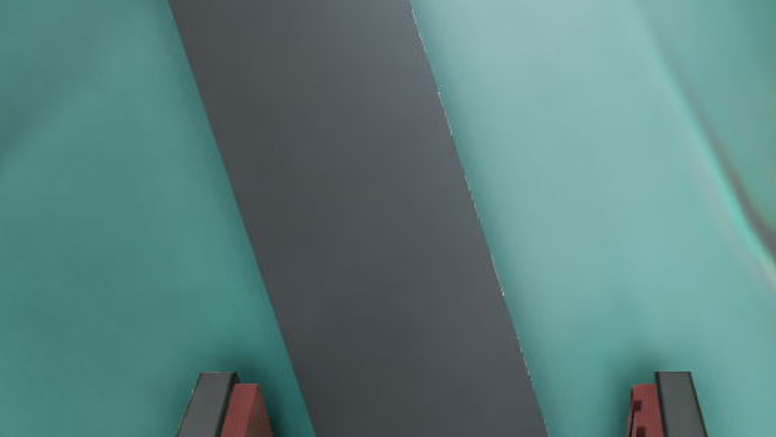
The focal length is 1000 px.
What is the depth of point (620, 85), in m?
0.14
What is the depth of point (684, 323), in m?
0.14
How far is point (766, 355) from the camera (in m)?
0.14
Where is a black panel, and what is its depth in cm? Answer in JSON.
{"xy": [411, 254], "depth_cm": 13.7}
